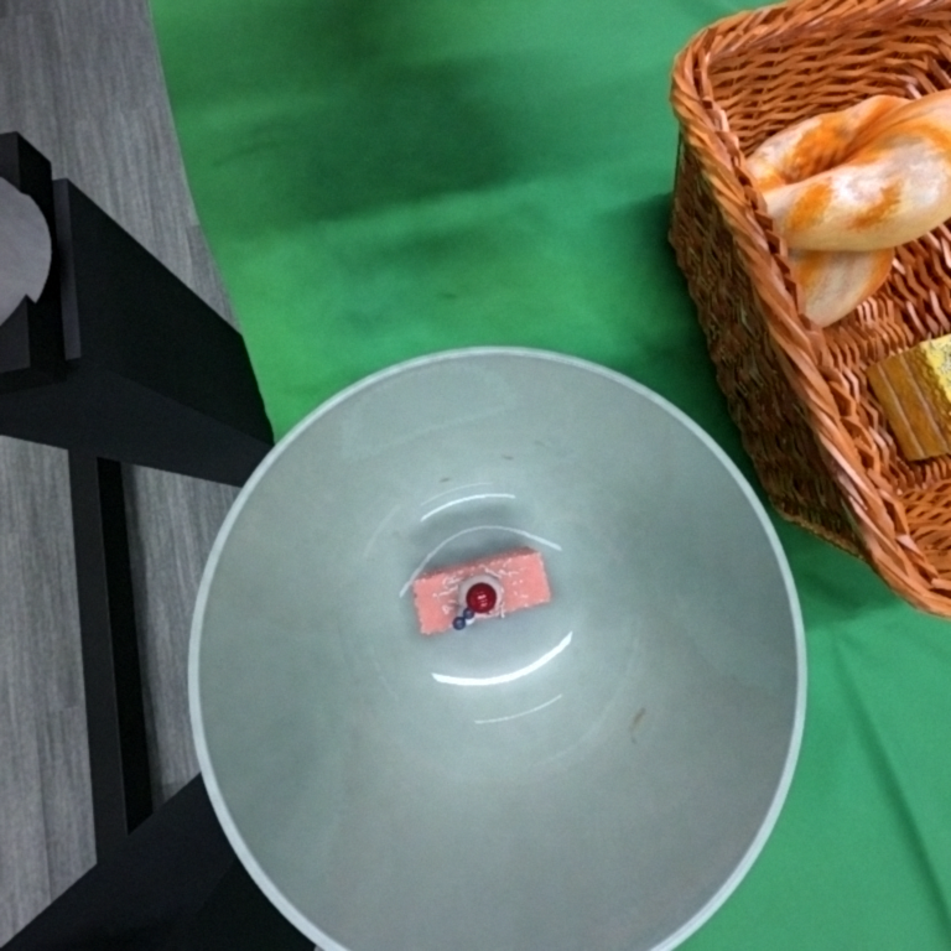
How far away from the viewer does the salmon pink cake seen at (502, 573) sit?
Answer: 18.0 centimetres
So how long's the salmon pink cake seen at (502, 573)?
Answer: 6.3 centimetres
